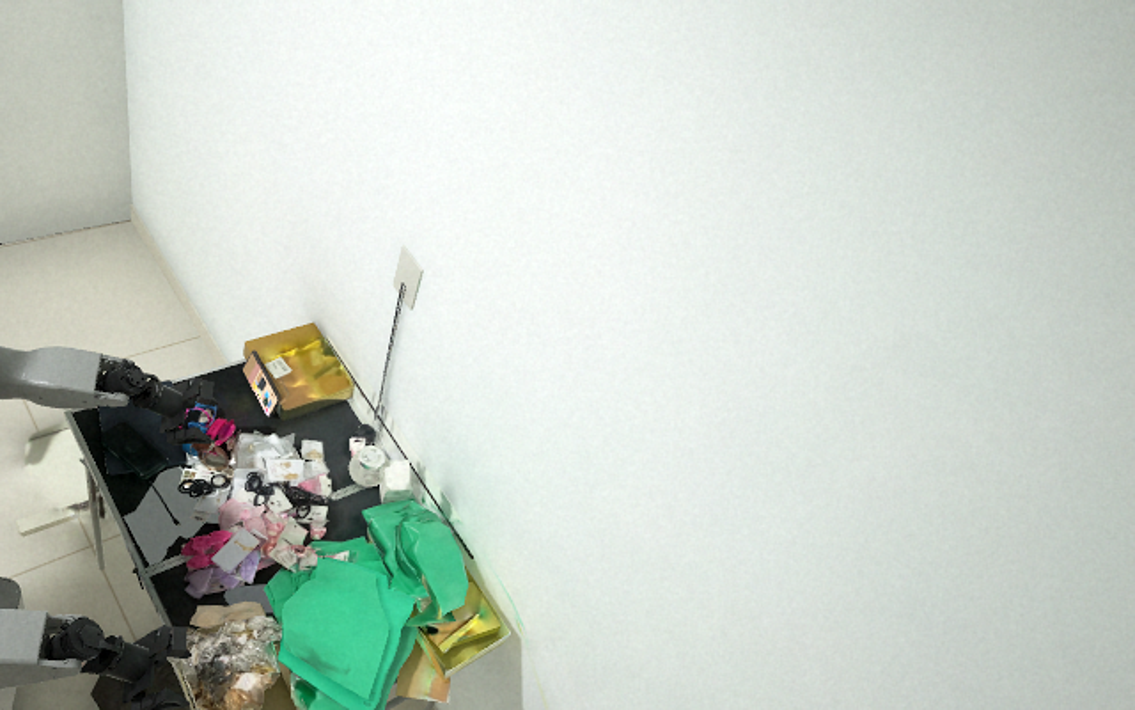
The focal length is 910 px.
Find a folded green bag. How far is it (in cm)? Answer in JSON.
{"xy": [446, 590], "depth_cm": 193.4}
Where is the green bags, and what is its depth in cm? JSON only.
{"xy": [353, 623], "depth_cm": 186.2}
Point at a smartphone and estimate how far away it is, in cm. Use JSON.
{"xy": [256, 380], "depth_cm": 220.9}
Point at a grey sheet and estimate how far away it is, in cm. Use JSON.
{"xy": [158, 524], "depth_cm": 193.6}
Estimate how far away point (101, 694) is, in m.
2.320
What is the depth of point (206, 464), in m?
2.048
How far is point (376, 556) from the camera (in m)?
2.038
